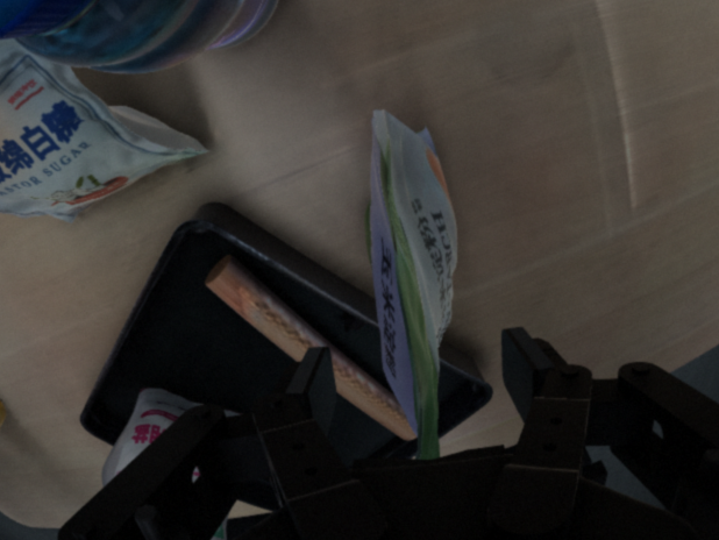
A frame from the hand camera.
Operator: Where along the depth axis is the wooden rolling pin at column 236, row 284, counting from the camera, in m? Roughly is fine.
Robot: 0.29 metres
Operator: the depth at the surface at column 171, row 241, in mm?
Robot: 256 millimetres
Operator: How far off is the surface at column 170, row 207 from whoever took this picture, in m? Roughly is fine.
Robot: 0.29 metres
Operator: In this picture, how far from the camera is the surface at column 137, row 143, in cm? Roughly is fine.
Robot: 18 centimetres
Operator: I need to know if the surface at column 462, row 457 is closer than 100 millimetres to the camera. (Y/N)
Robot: Y
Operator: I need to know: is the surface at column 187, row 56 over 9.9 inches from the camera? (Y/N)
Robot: N
